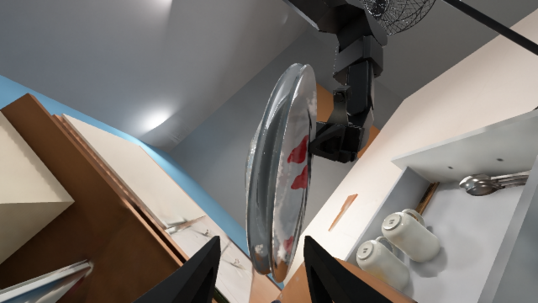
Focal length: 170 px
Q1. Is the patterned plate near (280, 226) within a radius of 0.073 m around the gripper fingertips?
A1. No.

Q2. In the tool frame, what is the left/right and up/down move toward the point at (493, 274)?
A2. Right 0.298 m, down 0.134 m.

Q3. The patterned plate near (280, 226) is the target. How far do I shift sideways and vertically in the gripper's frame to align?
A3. Right 0.021 m, down 0.068 m.

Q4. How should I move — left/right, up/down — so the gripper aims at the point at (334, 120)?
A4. Right 0.148 m, up 0.044 m.

